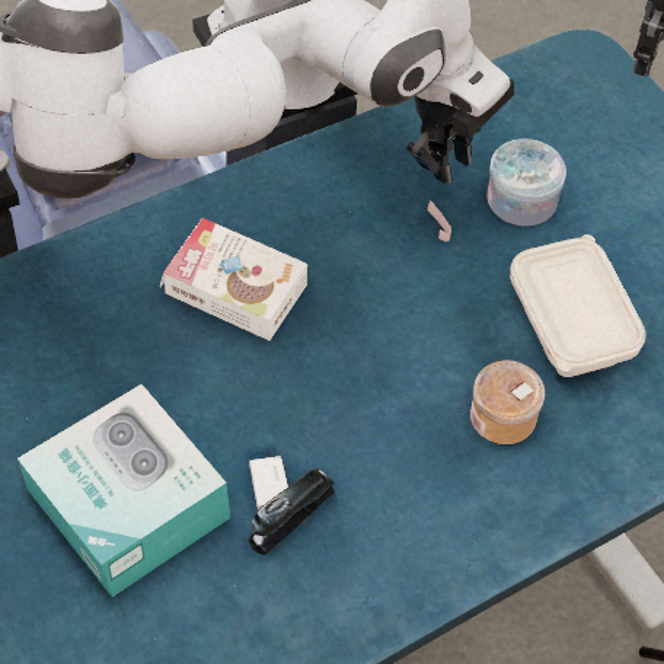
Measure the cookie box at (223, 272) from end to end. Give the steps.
Physical size ≈ 15.9 cm
Edge pixels: (177, 252), (294, 304)
Size in pixels = √((294 − 177)² + (304 − 252)²) = 128 px
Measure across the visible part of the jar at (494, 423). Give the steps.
Physical size ≈ 7.6 cm
Edge pixels: (470, 418), (531, 432)
Size in pixels = √((531 − 470)² + (432 − 418)²) = 63 px
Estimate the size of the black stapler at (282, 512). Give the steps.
Physical size ≈ 11.7 cm
Edge pixels: (249, 543), (326, 474)
Size in pixels = √((326 − 249)² + (543 − 474)²) = 103 px
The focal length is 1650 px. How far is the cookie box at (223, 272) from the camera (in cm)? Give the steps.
Distance = focal length × physical size / size in pixels = 1650 × 15.9 / 128 = 205.0 cm
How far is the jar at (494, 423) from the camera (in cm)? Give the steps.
Distance = focal length × physical size / size in pixels = 1650 × 7.6 / 63 = 199.0 cm
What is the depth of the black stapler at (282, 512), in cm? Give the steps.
Distance = focal length × physical size / size in pixels = 1650 × 11.7 / 103 = 187.4 cm
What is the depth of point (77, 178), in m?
1.678
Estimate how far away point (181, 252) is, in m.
2.067
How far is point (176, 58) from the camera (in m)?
1.676
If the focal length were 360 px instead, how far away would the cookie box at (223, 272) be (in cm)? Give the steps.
Distance = focal length × physical size / size in pixels = 360 × 15.9 / 128 = 44.7 cm
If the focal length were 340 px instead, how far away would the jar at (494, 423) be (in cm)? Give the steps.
Distance = focal length × physical size / size in pixels = 340 × 7.6 / 63 = 41.0 cm
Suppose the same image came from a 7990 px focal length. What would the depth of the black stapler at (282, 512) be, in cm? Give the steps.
Distance = focal length × physical size / size in pixels = 7990 × 11.7 / 103 = 907.6 cm
